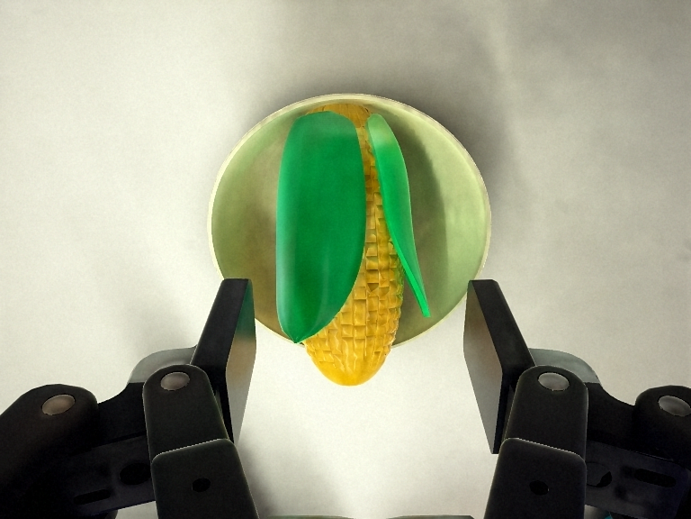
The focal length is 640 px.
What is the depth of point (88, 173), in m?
0.216
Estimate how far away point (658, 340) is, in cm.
24.5
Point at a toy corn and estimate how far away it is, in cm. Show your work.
Pixel: (346, 244)
Opposite edges: (319, 106), (364, 382)
Size in pixels = √((364 - 319)² + (382 - 106)²) = 280 px
Physical size ≈ 8.0 cm
Distance = focal length × physical size / size in pixels = 640 × 8.0 / 280 = 18.3 cm
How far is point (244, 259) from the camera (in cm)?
20.4
